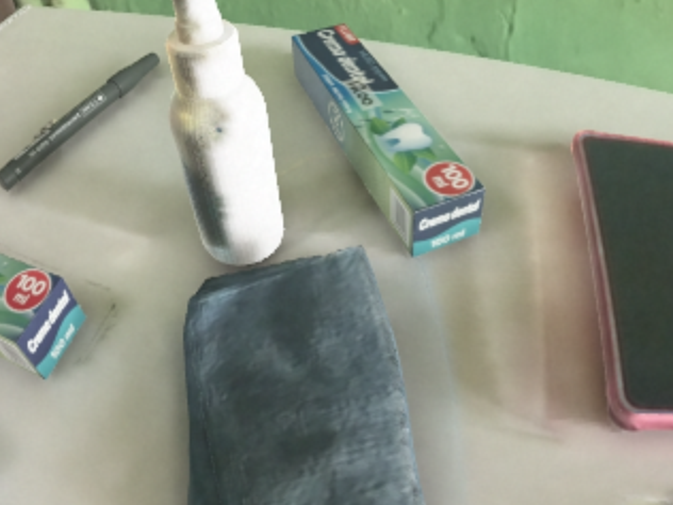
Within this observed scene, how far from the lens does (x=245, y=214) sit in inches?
11.16

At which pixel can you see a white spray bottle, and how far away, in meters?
(220,133), 0.247 meters

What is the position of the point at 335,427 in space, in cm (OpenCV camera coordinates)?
(-0.1, 6.4, 22.2)

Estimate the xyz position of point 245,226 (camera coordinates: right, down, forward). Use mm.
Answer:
(-42, -12, 289)

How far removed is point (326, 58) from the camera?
0.38m

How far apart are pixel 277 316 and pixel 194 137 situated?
0.266ft

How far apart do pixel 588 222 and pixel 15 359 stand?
0.945 feet

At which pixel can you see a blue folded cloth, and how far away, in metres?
(320, 465), 0.215 metres

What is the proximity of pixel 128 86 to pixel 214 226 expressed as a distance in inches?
7.24

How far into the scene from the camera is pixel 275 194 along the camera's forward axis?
0.30m

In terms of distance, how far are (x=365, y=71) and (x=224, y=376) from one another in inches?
8.22

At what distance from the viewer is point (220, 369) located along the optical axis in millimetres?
245

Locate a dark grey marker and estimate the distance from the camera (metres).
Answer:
[58, 135], 0.375 metres

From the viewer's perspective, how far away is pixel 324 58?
14.78 inches

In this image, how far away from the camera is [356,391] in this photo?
0.23 meters

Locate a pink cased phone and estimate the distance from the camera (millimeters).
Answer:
[635, 224], 288 millimeters

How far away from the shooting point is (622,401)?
0.770 ft

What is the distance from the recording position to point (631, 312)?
0.851 feet
